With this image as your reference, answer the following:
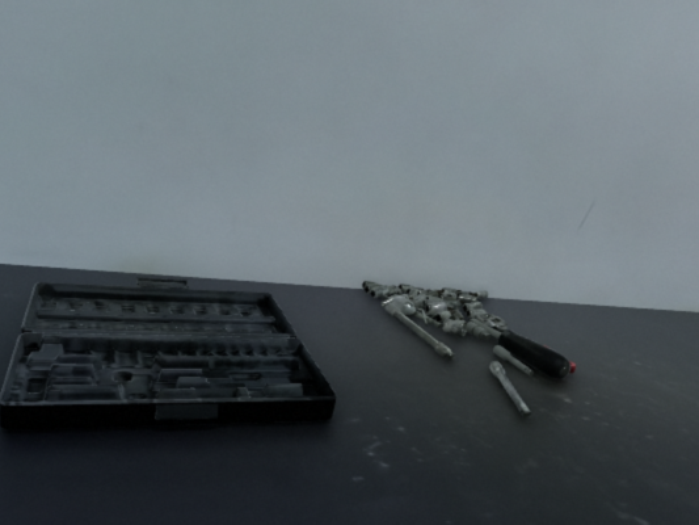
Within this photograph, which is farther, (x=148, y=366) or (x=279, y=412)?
(x=148, y=366)

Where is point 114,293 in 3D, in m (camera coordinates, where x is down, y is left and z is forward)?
(0.030, 0.229, 0.658)

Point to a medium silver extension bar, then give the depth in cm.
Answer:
(505,382), 61.4 cm

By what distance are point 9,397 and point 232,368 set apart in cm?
16.1

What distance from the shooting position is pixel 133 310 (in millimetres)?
637

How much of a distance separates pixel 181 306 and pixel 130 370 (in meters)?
0.160

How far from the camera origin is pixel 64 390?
44.8 cm

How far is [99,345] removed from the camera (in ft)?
1.758

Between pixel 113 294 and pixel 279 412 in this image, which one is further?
pixel 113 294

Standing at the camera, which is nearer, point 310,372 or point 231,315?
point 310,372

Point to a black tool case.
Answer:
(217, 341)

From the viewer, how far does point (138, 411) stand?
0.452 metres

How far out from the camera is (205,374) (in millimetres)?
526

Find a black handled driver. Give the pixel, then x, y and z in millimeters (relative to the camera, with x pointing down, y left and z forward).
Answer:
(542, 360), at (98, -193, 661)

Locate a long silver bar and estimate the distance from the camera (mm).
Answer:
(394, 311), 761 mm

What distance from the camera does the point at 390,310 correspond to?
0.769m

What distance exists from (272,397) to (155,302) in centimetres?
23.6

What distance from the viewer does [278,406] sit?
485 millimetres

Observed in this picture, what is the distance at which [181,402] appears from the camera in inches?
18.09

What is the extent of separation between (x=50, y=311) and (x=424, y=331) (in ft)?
1.189

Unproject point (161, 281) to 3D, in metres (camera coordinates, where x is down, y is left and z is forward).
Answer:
(0.020, 0.192, 0.690)
